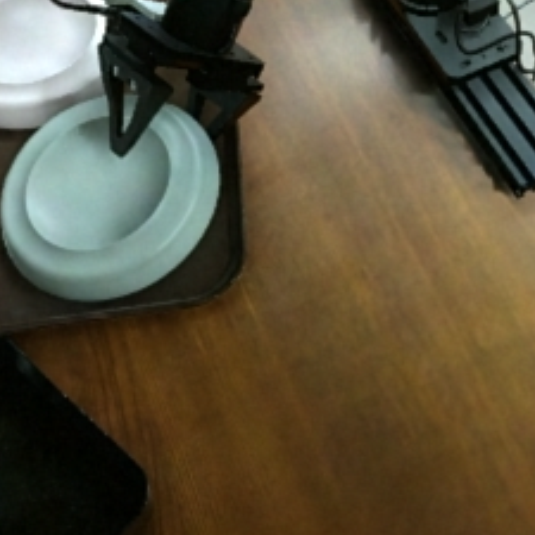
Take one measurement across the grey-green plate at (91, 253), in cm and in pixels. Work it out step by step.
Physical size: about 17.7 cm
Edge pixels: (28, 278), (189, 116)
Size in the image = sqrt((189 - 28)^2 + (278 - 116)^2) = 228 px
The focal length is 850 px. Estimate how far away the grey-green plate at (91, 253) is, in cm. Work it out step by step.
Depth = focal length * physical size / size in the image = 850 * 17.7 / 228 = 66.0 cm
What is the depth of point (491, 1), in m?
0.697
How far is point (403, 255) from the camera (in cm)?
64.6
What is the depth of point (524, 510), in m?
0.541
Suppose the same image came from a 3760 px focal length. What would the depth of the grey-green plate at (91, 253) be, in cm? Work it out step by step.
Depth = focal length * physical size / size in the image = 3760 * 17.7 / 228 = 291.9 cm
